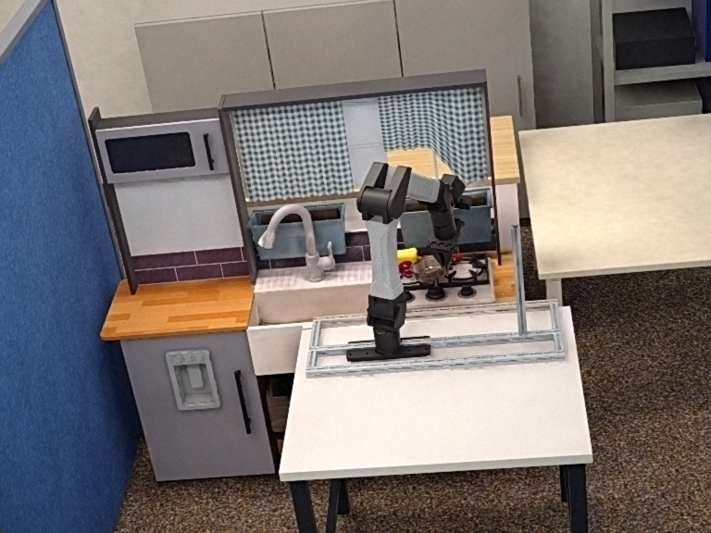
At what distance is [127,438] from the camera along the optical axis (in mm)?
3722

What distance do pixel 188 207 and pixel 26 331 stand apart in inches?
26.04

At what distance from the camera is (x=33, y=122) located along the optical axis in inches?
124.47

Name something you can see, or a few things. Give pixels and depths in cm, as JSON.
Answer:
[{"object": "silver metal container", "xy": [428, 270], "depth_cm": 340.6}, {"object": "microwave door", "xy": [146, 154], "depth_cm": 337.1}, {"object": "faucet", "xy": [267, 241], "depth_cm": 341.0}, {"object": "fridge door", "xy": [204, 415], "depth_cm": 355.7}]

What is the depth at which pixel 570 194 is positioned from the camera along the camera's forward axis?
12.603 feet

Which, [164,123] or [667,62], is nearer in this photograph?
[164,123]

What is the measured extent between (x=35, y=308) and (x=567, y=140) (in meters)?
1.842

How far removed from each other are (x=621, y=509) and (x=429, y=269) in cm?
79.2

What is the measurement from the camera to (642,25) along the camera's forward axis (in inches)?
177.88

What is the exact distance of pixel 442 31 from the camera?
4.322m

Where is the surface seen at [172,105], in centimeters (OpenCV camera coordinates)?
(-62.4, -54.8, 450.3)

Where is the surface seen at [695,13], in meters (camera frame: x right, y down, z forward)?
(1.170, -0.871, 4.538)

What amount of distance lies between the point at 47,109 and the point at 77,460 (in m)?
0.873

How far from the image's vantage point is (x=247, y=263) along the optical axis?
138.27 inches

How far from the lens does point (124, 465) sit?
12.047 feet

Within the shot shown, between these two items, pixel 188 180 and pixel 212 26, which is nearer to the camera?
pixel 188 180

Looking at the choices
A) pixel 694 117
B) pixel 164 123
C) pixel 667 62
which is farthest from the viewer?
pixel 667 62

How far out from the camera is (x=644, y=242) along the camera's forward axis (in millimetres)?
3561
